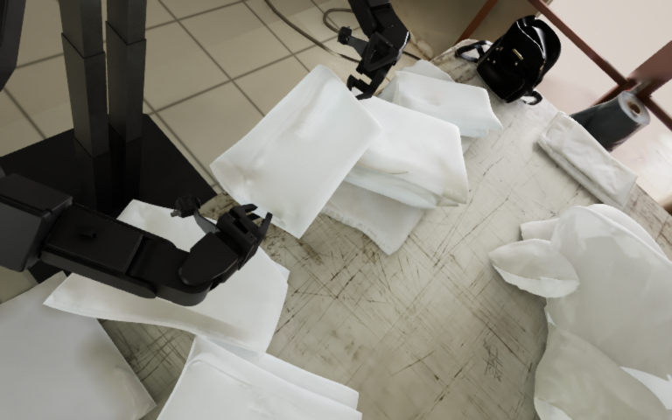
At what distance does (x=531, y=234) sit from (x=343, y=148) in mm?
792

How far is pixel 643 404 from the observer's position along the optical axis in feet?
3.42

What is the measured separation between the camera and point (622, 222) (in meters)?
1.31

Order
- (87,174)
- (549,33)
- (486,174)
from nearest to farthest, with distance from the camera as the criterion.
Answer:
(87,174) < (486,174) < (549,33)

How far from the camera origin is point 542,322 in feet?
4.24

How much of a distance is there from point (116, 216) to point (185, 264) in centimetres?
99.6

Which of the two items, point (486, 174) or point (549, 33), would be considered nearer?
point (486, 174)

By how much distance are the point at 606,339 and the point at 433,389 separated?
0.46 metres

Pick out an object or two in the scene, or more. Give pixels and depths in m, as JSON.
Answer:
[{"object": "black leather backpack", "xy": [520, 49], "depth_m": 1.586}]

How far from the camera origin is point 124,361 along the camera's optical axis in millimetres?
834

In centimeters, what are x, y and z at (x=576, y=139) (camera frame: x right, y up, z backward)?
(88.0, 25.8, -171.1)

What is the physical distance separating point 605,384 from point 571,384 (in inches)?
2.89

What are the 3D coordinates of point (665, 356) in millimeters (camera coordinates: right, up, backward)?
(734, -327, -1041)

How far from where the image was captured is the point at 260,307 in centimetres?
88.7

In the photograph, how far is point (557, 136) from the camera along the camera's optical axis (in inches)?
66.77

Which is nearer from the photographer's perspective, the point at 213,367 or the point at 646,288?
the point at 213,367

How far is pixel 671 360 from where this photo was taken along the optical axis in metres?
1.03

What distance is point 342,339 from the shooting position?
1049 mm
